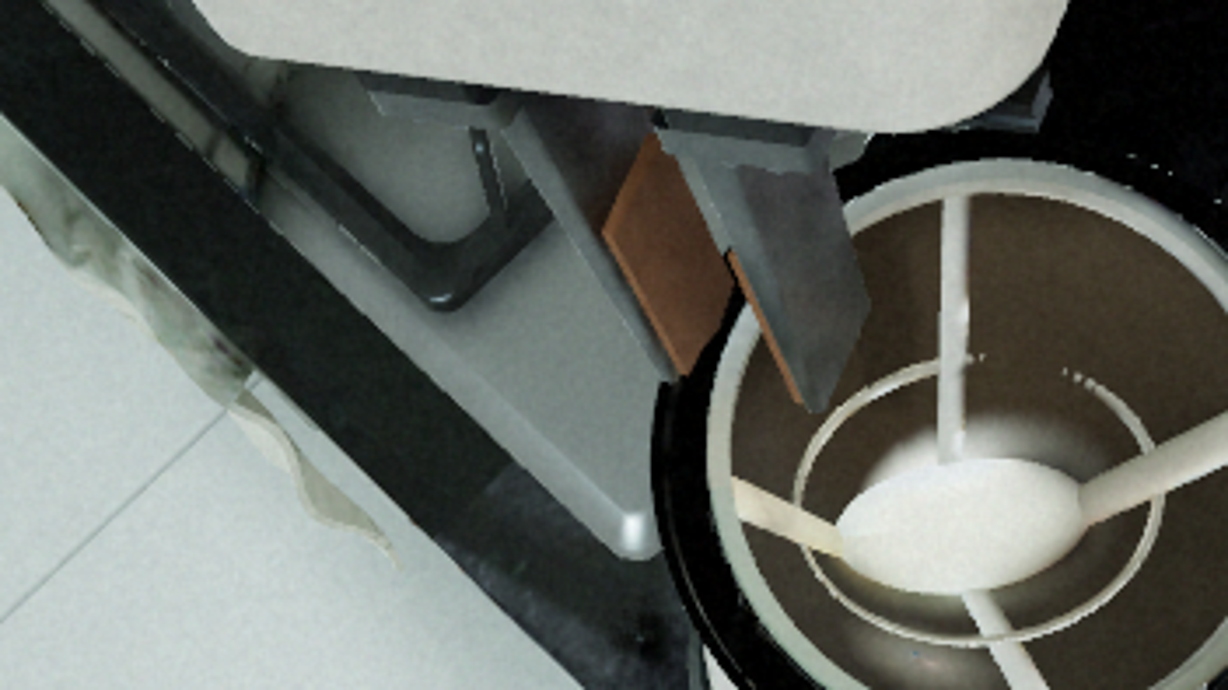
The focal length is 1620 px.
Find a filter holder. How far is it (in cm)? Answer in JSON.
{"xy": [1040, 436], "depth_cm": 41.9}
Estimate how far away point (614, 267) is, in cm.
30.3
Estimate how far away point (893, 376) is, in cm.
39.7
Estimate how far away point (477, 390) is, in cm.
67.3
